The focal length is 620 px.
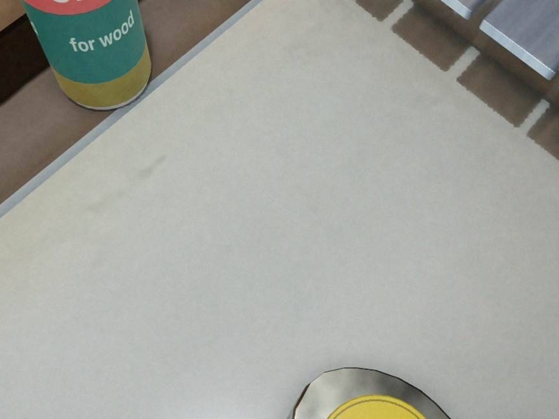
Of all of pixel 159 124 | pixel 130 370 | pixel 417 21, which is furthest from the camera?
pixel 417 21

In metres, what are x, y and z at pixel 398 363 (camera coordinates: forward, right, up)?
(0.234, 0.045, -0.058)

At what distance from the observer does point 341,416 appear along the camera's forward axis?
0.19 meters

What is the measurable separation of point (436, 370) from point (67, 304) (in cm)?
14.2

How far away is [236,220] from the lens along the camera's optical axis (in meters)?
0.25

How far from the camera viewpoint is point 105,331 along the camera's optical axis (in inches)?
9.16

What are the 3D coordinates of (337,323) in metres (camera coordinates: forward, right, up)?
(0.239, 0.022, -0.044)

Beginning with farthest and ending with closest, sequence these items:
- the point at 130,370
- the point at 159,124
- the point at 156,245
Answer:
the point at 159,124 > the point at 156,245 > the point at 130,370

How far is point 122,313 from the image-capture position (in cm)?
23.6

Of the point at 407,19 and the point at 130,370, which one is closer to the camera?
the point at 130,370

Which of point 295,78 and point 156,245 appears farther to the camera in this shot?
point 295,78

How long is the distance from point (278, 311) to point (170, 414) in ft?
0.18

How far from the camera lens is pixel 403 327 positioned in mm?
240

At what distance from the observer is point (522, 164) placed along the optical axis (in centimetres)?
27.2

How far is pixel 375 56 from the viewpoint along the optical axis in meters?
0.29

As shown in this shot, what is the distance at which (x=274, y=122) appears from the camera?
0.898 ft

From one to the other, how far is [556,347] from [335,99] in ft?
0.45

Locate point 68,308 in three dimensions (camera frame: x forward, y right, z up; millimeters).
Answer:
(235, -80, -37)

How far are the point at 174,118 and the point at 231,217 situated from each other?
5.3 centimetres

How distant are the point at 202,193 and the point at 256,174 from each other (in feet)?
0.08

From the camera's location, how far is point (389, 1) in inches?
12.02

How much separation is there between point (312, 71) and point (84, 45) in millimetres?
102
